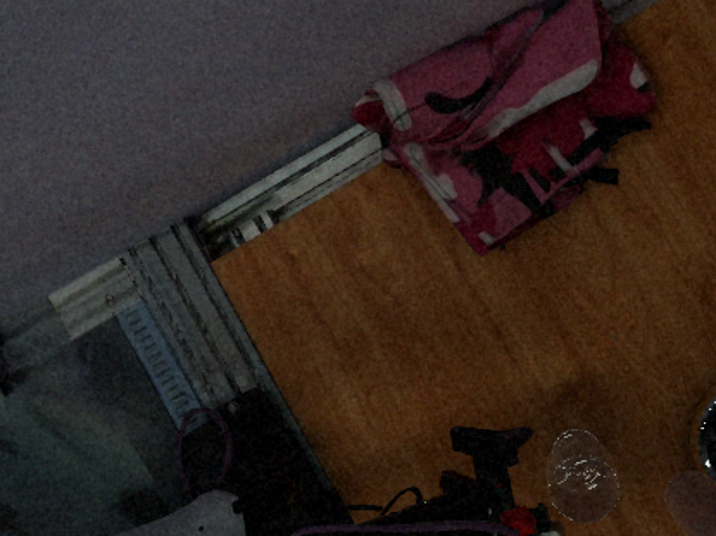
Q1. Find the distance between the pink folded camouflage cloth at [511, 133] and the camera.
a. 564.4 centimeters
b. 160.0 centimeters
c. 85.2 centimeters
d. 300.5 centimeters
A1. c

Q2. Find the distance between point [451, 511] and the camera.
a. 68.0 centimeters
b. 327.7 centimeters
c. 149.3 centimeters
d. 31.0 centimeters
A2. a

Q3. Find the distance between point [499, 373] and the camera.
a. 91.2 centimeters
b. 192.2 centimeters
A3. a

